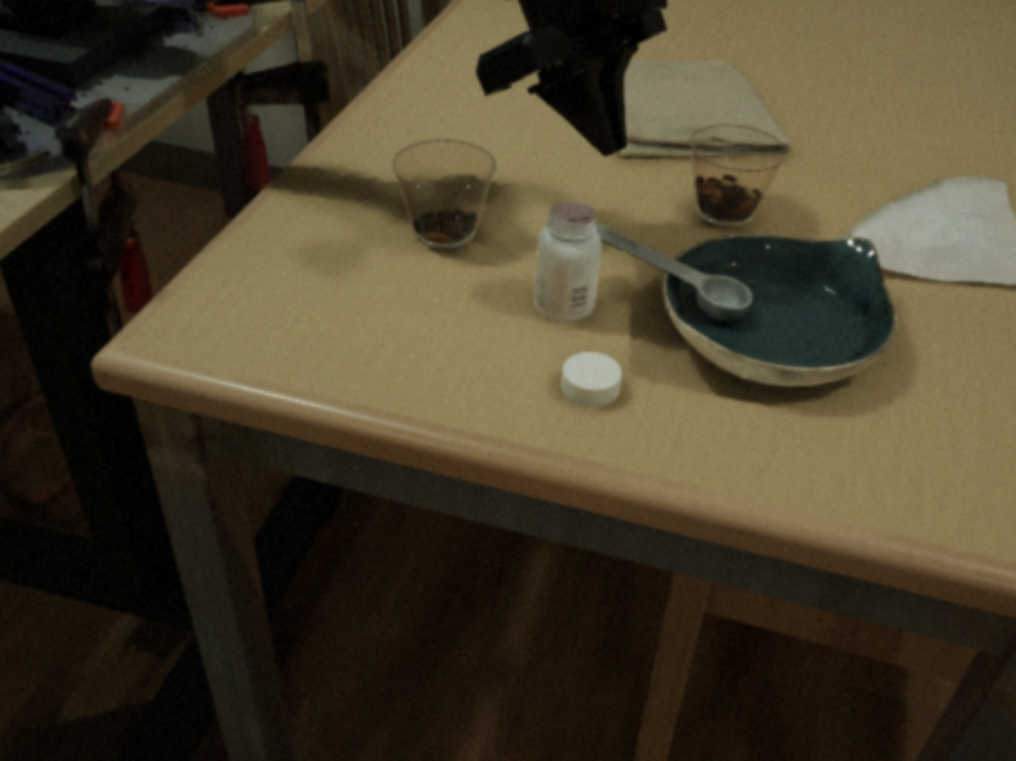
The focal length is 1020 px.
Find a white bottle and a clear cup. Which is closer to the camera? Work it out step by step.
White bottle: pixel (577, 271), depth ≈ 79.3 cm
Clear cup: pixel (431, 176), depth ≈ 91.9 cm
Comparison: 79.3 < 91.9
Closer: white bottle
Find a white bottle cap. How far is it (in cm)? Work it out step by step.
Pixel: (597, 386)
Opposite edges: (561, 379), (620, 379)
Apparent size = 620 - 561 = 59 px
True size ≈ 4.4 cm
Depth = focal length · true size / apparent size = 1020 · 4.4 / 59 = 76.1 cm
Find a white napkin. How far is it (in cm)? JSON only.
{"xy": [969, 234], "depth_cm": 95.0}
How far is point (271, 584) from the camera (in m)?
1.44
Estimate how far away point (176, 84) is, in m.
0.90
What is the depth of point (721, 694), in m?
1.45
